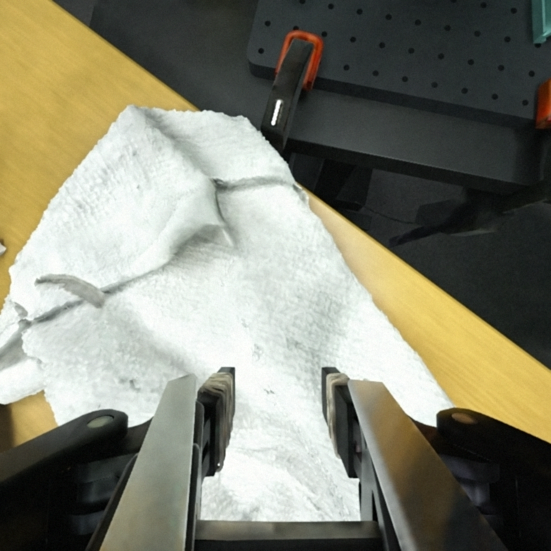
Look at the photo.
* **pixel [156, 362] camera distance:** 139 millimeters
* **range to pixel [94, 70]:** 168 millimeters
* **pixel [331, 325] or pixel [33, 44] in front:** pixel [331, 325]
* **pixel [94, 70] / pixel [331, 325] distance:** 254 millimeters
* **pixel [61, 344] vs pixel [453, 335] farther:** pixel [453, 335]
